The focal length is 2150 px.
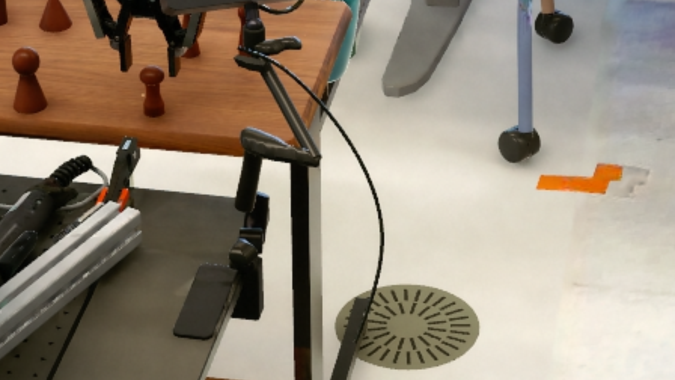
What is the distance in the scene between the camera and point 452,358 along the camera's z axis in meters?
3.246

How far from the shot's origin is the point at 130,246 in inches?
85.18

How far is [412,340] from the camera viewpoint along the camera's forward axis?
3.285 metres

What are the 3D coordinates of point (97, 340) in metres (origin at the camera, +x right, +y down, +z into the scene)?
(-0.231, 0.144, 2.064)

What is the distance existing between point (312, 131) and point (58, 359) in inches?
27.65

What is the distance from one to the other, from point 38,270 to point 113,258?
95 millimetres

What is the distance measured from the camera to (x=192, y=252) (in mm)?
2190

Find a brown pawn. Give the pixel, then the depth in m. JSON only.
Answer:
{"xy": [26, 67], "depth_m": 2.372}

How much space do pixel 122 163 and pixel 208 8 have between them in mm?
249

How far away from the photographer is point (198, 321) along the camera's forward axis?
2.079m

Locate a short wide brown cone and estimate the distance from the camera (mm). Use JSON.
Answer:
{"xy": [61, 18], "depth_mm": 2560}

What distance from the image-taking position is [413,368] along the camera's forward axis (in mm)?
3225

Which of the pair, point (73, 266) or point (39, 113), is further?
point (39, 113)

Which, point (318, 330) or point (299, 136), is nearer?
point (299, 136)

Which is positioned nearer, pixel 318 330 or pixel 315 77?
pixel 315 77

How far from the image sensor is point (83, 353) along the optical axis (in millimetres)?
2045

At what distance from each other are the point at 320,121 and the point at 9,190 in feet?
1.770

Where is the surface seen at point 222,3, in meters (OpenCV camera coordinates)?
(-0.111, -0.180, 2.076)

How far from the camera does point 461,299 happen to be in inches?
132.86
